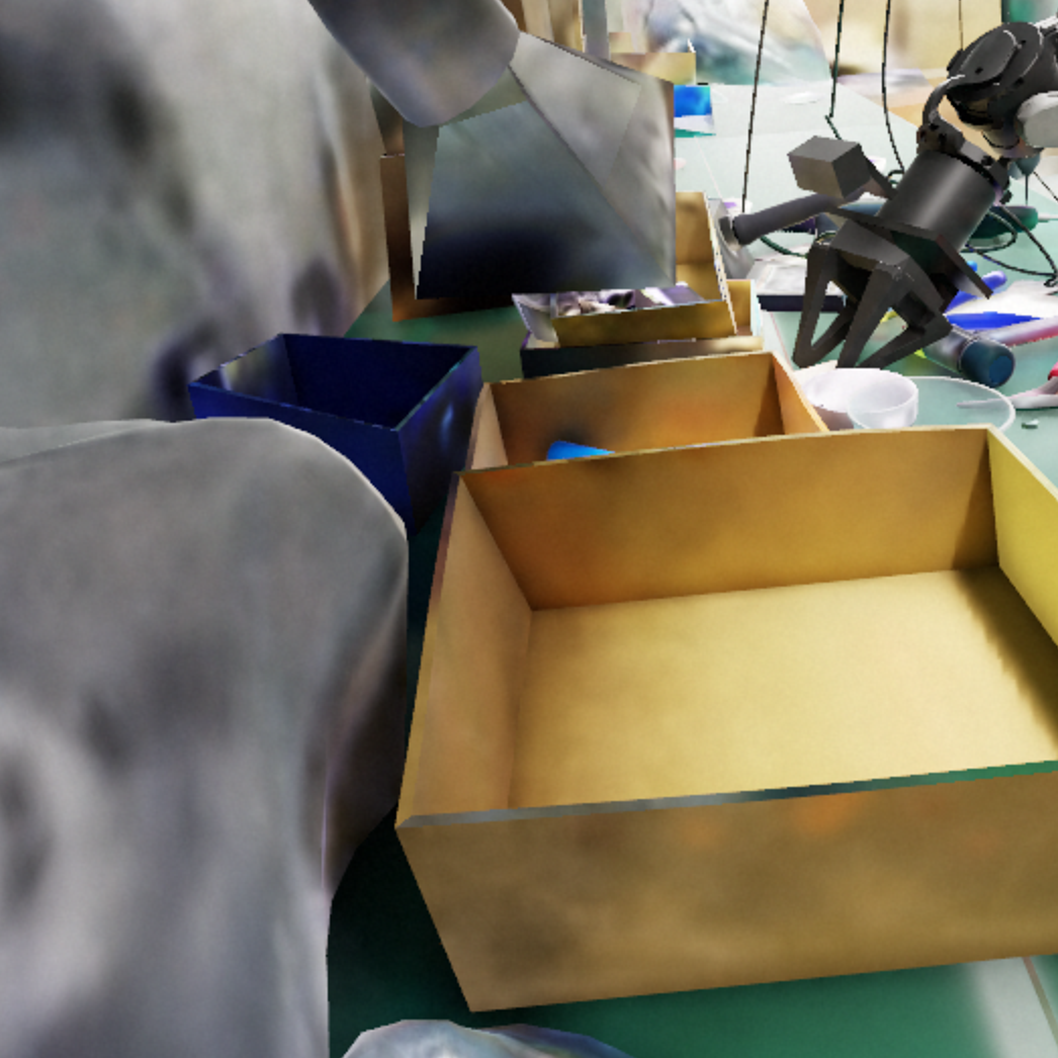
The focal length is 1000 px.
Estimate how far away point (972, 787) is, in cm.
24.1
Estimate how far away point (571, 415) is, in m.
0.56
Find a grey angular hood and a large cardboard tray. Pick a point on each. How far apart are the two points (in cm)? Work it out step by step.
Grey angular hood: pixel (543, 170), depth ≈ 50.6 cm
Large cardboard tray: pixel (818, 729), depth ≈ 35.8 cm
Gap across the image ≈ 25.8 cm
Depth gap = 50.6 - 35.8 = 14.8 cm
Distance = √(gap across the image² + depth gap²) = √(25.8² + 14.8²) = 29.7 cm
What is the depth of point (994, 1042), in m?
0.25
